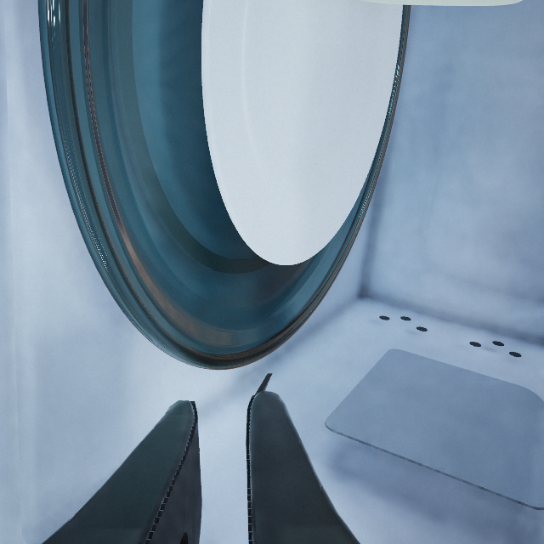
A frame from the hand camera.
Operator: Please report the distance between the fingertips and the white round plate located at (283, 178). Measure in m.
Robot: 0.131 m in a straight line.
Operator: Are the jaws nearer the spot at (53, 274) or the spot at (310, 100)?
Robot: The spot at (53, 274) is nearest.
Operator: Report the spot at (438, 541)'s offset above or below the gripper's aim line in the gripper's frame. Measure in m.
Robot: Go 0.086 m down.
